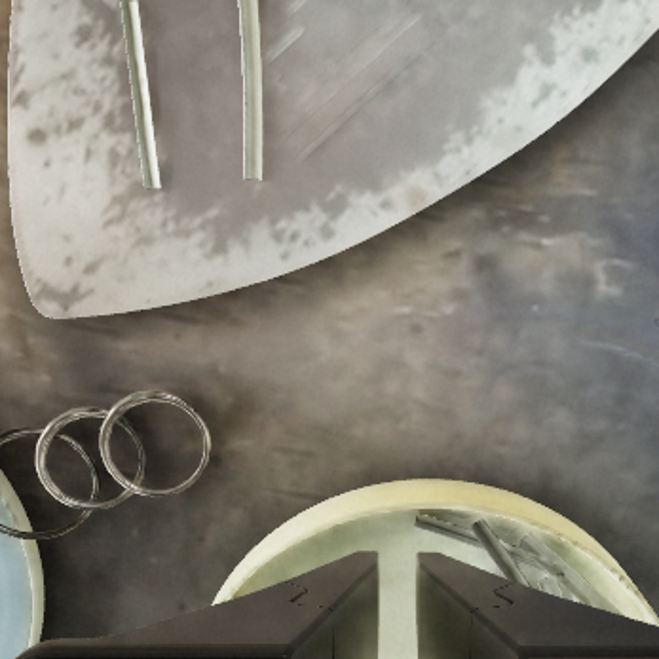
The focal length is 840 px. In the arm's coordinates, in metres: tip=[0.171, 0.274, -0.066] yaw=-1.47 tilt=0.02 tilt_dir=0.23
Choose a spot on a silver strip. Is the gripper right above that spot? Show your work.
Silver strip: pixel (251, 97)
Where the gripper would land: (396, 513)
Offset right in the image ≈ -0.027 m
Offset up in the image ≈ 0.084 m
Image right, in the arm's axes = (cos(yaw), sin(yaw)) = (cos(-1.47), sin(-1.47)) = (0.101, -0.995)
Image up, in the arm's axes = (-sin(yaw), cos(yaw)) = (0.995, 0.101)
Move = offset right * image right + offset up * image up = -0.027 * (0.101, -0.995) + 0.084 * (0.995, 0.101) = (0.081, 0.035) m
New position = tip + move = (0.171, 0.274) + (0.081, 0.035) = (0.252, 0.309) m
Distance to move = sqrt(0.081^2 + 0.035^2) = 0.088 m
Lined up (within 0.02 m)? 0.088 >= 0.02, so no
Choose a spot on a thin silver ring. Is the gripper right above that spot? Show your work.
Thin silver ring: pixel (126, 483)
Where the gripper would land: (396, 513)
Offset right in the image ≈ -0.056 m
Offset up in the image ≈ 0.008 m
Image right, in the arm's axes = (cos(yaw), sin(yaw)) = (cos(-1.47), sin(-1.47)) = (0.101, -0.995)
Image up, in the arm's axes = (-sin(yaw), cos(yaw)) = (0.995, 0.101)
Move = offset right * image right + offset up * image up = -0.056 * (0.101, -0.995) + 0.008 * (0.995, 0.101) = (0.002, 0.057) m
New position = tip + move = (0.171, 0.274) + (0.002, 0.057) = (0.173, 0.331) m
Distance to move = sqrt(0.002^2 + 0.057^2) = 0.057 m
Lined up (within 0.02 m)? 0.057 >= 0.02, so no
